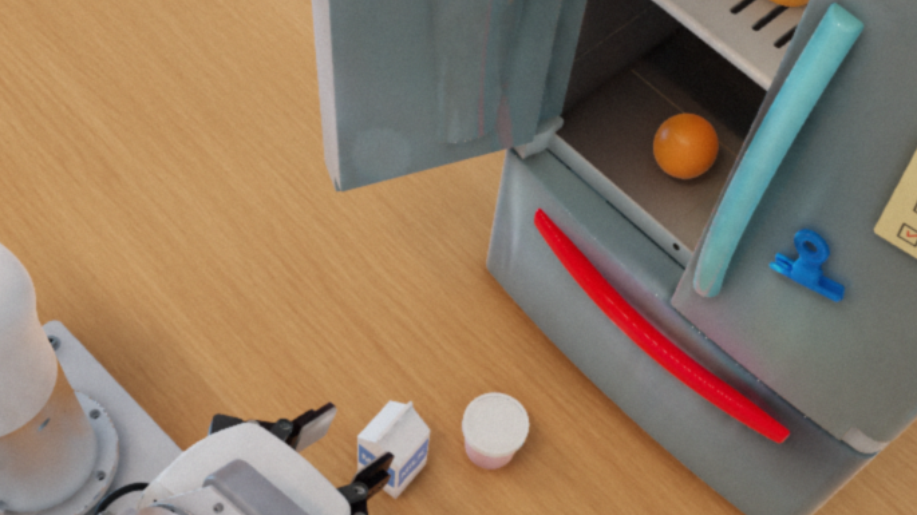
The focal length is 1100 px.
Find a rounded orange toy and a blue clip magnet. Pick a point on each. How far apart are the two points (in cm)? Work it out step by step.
Rounded orange toy: at (682, 137), depth ~ 82.6 cm
Blue clip magnet: at (813, 265), depth ~ 67.7 cm
Offset across the image ~ 12.0 cm
Depth offset = 82.6 - 67.7 = 14.9 cm
Total distance = sqrt(offset across the image**2 + depth offset**2) = sqrt(12.0**2 + 14.9**2) = 19.1 cm
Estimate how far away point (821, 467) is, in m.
0.83
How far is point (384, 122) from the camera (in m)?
0.76
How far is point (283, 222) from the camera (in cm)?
105.4
